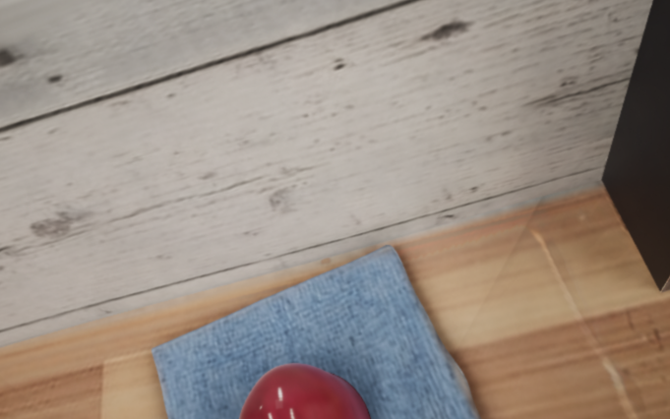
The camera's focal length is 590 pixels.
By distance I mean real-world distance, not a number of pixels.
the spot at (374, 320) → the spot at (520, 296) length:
2.2 in
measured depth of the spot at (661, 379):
7.6 in
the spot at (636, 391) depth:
7.6 in
